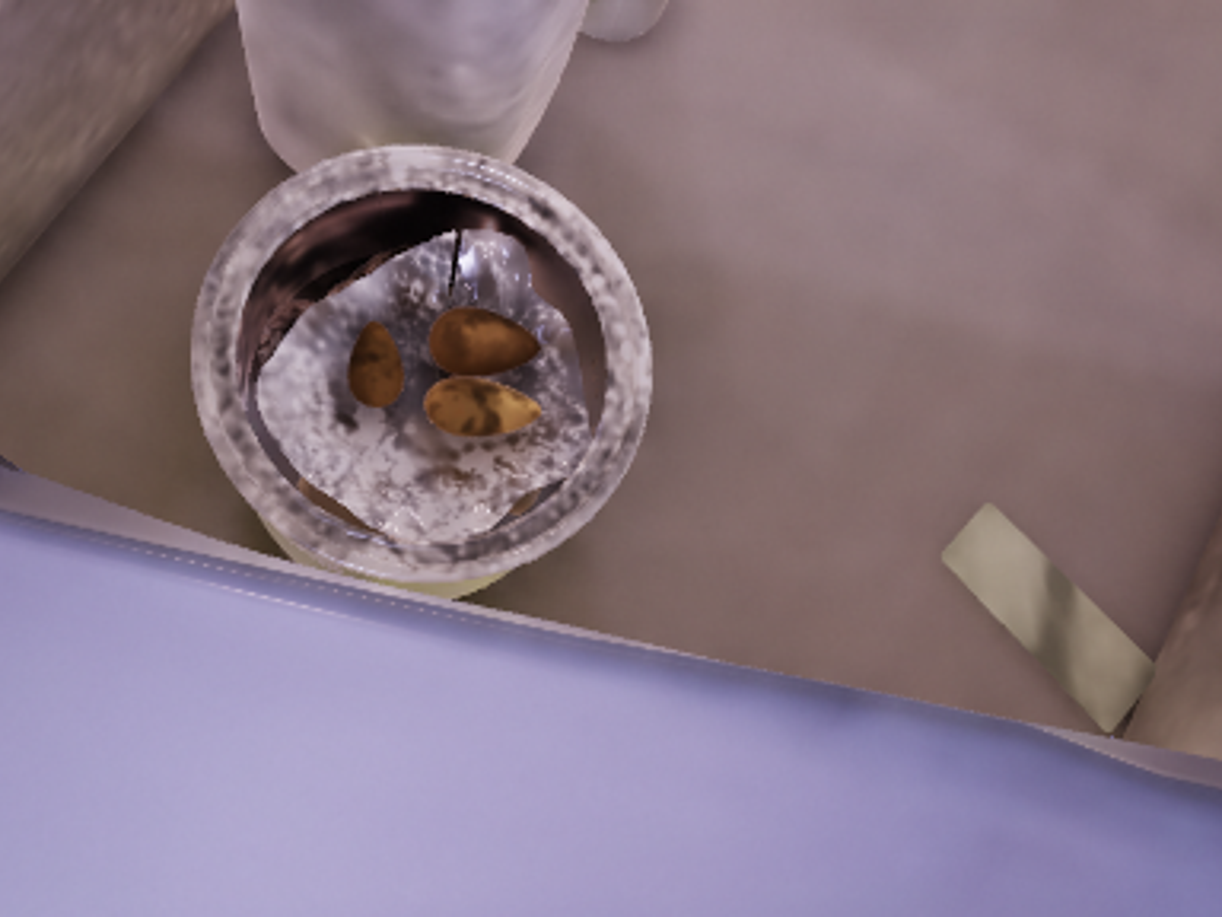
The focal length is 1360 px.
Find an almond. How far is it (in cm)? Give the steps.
Position in the image: (383, 377)
Edge pixels: (375, 322), (375, 406)
Apparent span = 406 - 322 = 84 px
Actual span ~ 1.7 cm
Depth = focal length * actual span / apparent span = 1360 * 1.7 / 84 = 27.5 cm
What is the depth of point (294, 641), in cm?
15.9
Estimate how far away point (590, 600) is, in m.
0.305
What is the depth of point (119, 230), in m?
0.316
